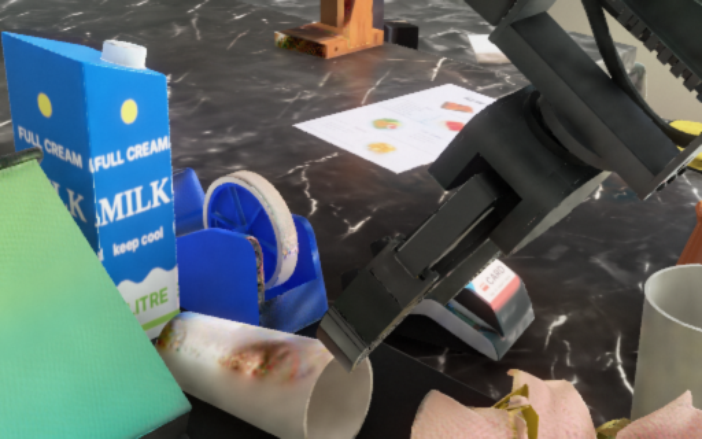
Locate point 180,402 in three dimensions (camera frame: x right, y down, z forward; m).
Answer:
(-0.099, 0.107, 0.633)

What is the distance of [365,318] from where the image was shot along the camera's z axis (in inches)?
19.84

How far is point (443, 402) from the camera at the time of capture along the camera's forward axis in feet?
1.595

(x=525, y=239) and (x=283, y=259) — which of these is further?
(x=283, y=259)

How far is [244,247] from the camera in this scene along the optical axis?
0.727 metres

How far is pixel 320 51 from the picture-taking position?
5.640 feet

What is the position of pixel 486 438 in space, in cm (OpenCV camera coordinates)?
(6.0, 9.7, 48.2)

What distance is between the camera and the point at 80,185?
68.5 centimetres

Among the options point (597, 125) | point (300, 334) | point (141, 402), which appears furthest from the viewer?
point (300, 334)

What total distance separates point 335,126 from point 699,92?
101.1cm

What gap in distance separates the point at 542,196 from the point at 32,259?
303 millimetres

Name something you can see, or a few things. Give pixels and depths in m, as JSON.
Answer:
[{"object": "brown wooden stand", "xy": [337, 28], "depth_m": 1.797}, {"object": "white menu sheet", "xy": [372, 136], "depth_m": 1.403}]

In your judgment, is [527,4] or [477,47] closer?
[527,4]

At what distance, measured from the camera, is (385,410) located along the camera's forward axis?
0.681m

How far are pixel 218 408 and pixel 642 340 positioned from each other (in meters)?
0.284

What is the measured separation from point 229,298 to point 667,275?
302 mm

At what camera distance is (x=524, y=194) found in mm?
469

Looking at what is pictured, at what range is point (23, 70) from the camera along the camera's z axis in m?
0.691
